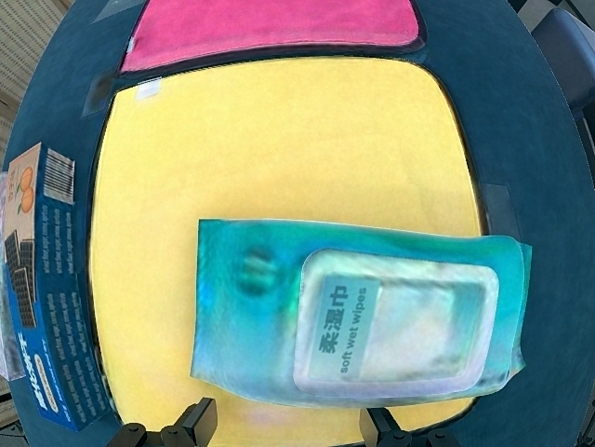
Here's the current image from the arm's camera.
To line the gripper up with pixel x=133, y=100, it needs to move 131 millimeters left.
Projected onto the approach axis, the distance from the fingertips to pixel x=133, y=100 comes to 12 millimeters.
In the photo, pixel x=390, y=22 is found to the right of the gripper.
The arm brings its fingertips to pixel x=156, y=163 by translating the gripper 94 millimeters left, 159 millimeters up and 11 millimeters forward.
